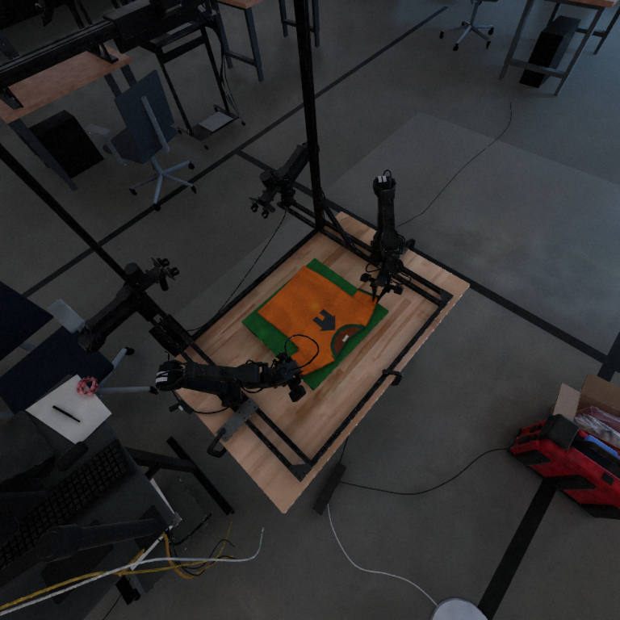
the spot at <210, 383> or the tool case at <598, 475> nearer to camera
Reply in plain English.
From the camera's viewpoint, the closer of the spot at <210, 383> and the tool case at <598, 475> is the spot at <210, 383>.
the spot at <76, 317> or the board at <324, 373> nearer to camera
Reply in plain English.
From the camera's viewpoint, the closer of the spot at <76, 317> and the board at <324, 373> is the board at <324, 373>.
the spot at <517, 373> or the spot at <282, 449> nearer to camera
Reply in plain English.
From the camera's viewpoint, the closer of the spot at <517, 373> and the spot at <282, 449> is the spot at <282, 449>.
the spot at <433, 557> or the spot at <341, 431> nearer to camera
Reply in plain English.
From the camera's viewpoint, the closer of the spot at <433, 557> and the spot at <341, 431> is the spot at <341, 431>.
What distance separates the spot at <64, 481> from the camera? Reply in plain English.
The spot at <64, 481> is at a depth of 103 cm.
